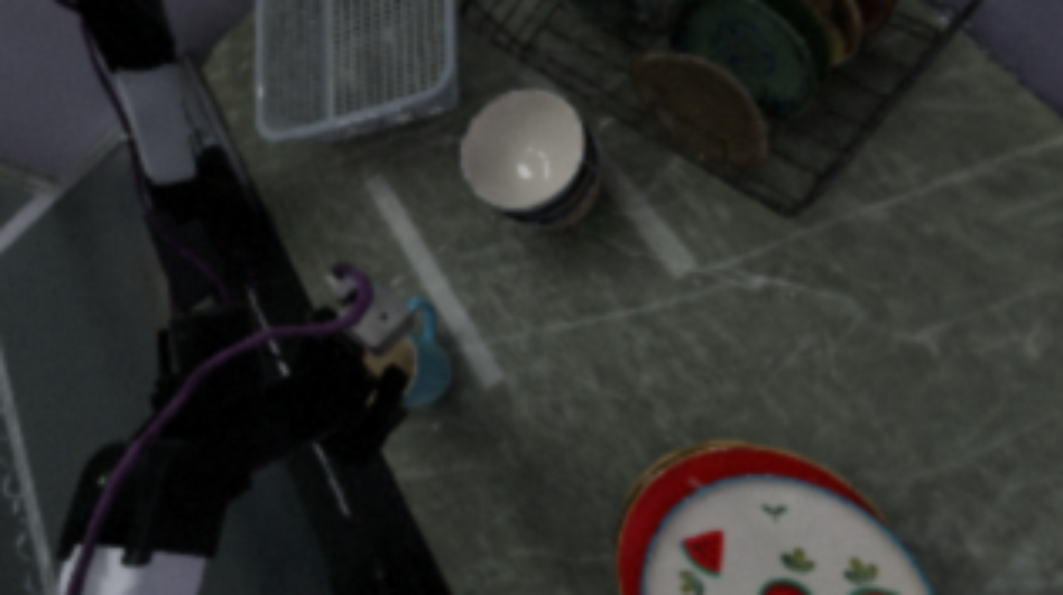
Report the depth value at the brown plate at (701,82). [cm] The camera depth at the brown plate at (701,82) is 59.2 centimetres.
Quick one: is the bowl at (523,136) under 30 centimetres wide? yep
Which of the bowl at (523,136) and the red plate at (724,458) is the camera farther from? Given the bowl at (523,136) and the red plate at (724,458), the farther one from the lens is the bowl.
